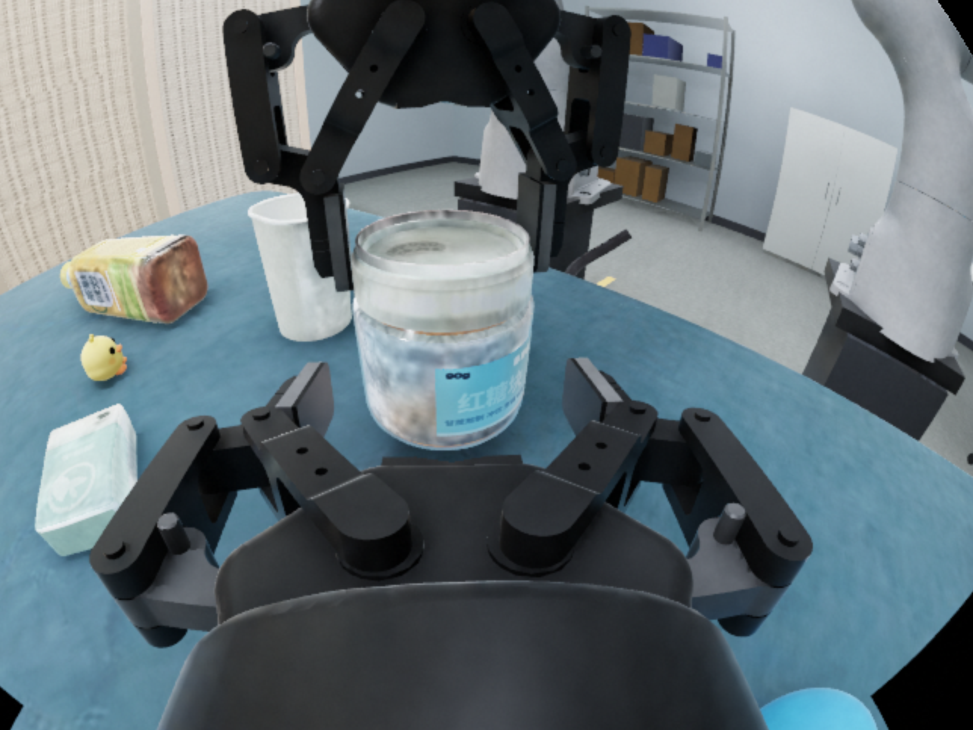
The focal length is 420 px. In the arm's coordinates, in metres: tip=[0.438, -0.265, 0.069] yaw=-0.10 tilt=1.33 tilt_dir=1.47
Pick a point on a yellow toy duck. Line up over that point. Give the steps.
Yellow toy duck: pixel (100, 365)
Where the gripper would land: (448, 442)
Error right in the image ≈ -0.226 m
Error up in the image ≈ 0.051 m
Image right, in the arm's axes = (cos(yaw), sin(yaw)) = (cos(-0.10), sin(-0.10)) = (0.995, -0.100)
Image up, in the arm's axes = (-sin(yaw), cos(yaw)) = (0.100, 0.995)
Move = error right × image right + error up × image up = -0.226 × (0.995, -0.100) + 0.051 × (0.100, 0.995) = (-0.220, 0.073) m
New position = tip + move = (0.438, -0.265) + (-0.220, 0.073) = (0.218, -0.192) m
Length of the move = √((-0.220)² + 0.073²) = 0.232 m
Lined up already (within 0.02 m)? 0.232 ≥ 0.02, so no
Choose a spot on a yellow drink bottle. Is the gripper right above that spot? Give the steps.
Yellow drink bottle: pixel (112, 268)
Where the gripper would land: (448, 442)
Error right in the image ≈ -0.262 m
Error up in the image ≈ 0.131 m
Image right, in the arm's axes = (cos(yaw), sin(yaw)) = (cos(-0.10), sin(-0.10)) = (0.995, -0.100)
Image up, in the arm's axes = (-sin(yaw), cos(yaw)) = (0.100, 0.995)
Move = error right × image right + error up × image up = -0.262 × (0.995, -0.100) + 0.131 × (0.100, 0.995) = (-0.248, 0.157) m
New position = tip + move = (0.438, -0.265) + (-0.248, 0.157) = (0.190, -0.108) m
Length of the move = √((-0.248)² + 0.157²) = 0.294 m
Lined up (within 0.02 m)? 0.294 ≥ 0.02, so no
